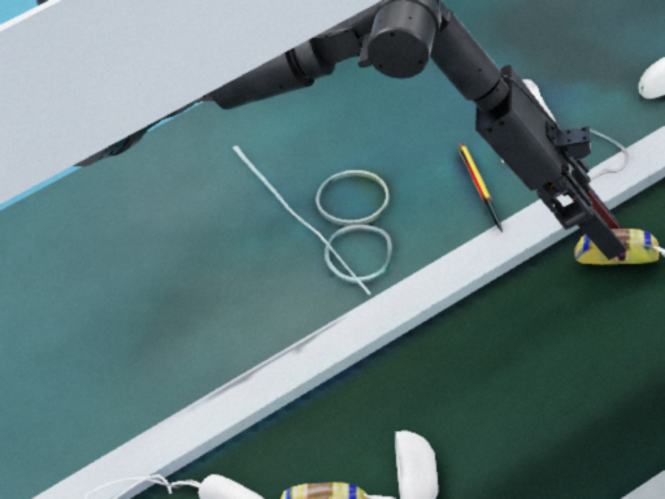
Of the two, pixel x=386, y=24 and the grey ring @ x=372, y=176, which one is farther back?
grey ring @ x=372, y=176
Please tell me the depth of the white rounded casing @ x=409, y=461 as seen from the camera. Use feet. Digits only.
5.5
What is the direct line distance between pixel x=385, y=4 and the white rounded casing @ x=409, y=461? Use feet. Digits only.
1.5
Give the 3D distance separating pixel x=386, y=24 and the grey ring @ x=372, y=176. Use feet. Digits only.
1.2
